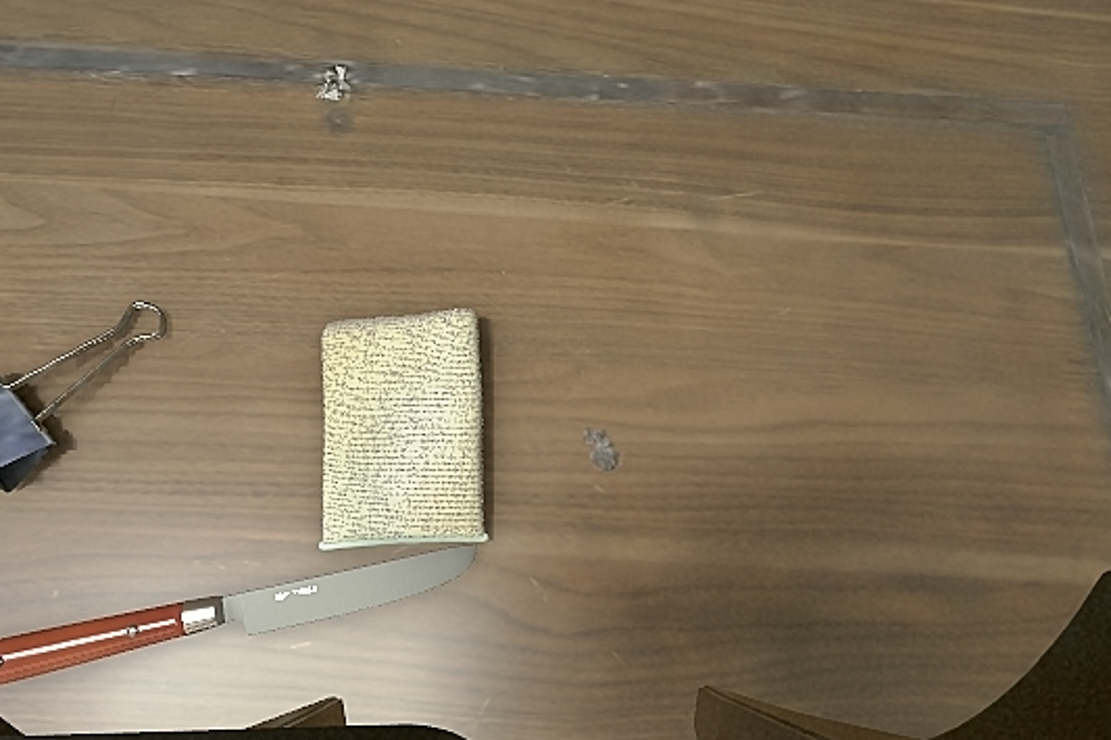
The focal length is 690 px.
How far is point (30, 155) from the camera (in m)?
0.370
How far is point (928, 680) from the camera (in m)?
0.312
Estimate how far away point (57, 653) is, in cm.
28.4
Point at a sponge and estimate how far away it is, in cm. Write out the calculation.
Pixel: (378, 442)
Edge pixels: (395, 317), (403, 543)
Size in pixels = sqrt((403 - 395)^2 + (543 - 317)^2) = 226 px
Actual size ≈ 10.4 cm
Distance = focal length * actual size / size in pixels = 690 * 10.4 / 226 = 31.8 cm
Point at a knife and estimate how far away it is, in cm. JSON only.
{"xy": [261, 611], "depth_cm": 30.1}
